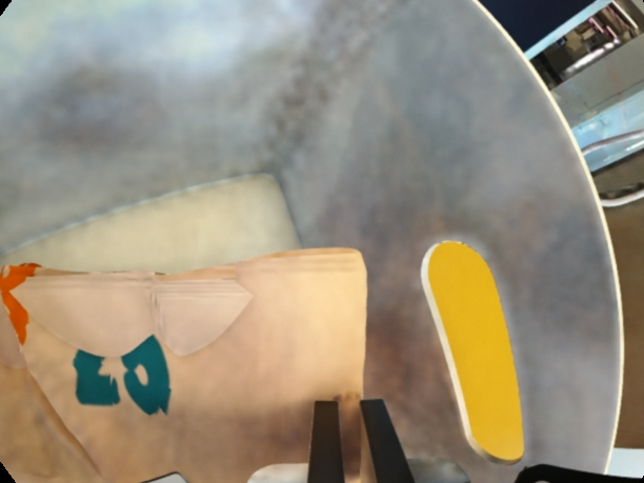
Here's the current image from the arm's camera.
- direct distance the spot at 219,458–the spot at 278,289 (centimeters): 7
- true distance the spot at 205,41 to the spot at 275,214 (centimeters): 12
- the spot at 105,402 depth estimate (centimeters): 7
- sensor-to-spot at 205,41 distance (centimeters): 7
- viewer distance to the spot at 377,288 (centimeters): 12
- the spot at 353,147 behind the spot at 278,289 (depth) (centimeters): 3
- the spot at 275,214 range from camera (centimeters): 18
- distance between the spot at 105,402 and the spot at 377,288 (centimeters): 13
